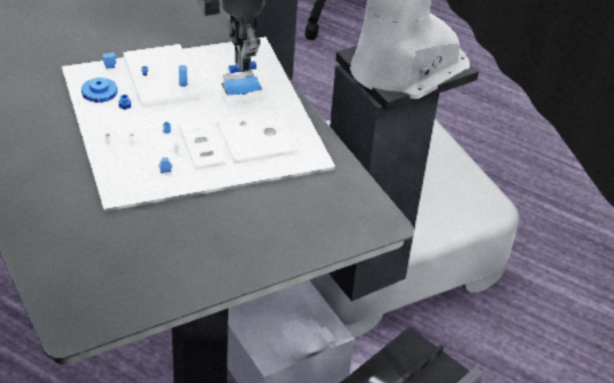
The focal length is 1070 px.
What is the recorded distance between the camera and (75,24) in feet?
6.694

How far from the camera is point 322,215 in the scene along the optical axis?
1696mm

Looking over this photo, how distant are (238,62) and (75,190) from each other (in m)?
0.381

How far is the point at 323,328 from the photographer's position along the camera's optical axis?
2286 millimetres

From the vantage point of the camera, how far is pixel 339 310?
238.4 cm

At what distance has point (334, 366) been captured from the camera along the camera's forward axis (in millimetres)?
2312

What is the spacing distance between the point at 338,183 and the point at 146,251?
34.1 centimetres

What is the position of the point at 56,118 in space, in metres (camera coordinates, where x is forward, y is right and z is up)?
(1.833, -0.428, 0.125)

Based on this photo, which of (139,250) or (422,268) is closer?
(139,250)

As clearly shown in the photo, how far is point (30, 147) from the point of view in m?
1.774

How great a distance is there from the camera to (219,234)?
5.420ft

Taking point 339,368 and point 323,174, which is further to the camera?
point 339,368

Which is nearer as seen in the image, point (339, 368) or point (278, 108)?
point (278, 108)

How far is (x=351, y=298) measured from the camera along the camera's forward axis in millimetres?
2255

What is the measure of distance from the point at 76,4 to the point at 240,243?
721 millimetres

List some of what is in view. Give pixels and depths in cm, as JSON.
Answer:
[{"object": "white board", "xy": [267, 127], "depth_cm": 182.4}]

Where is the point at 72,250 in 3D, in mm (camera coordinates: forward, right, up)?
(1608, -352, -88)

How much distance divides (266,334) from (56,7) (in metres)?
0.796
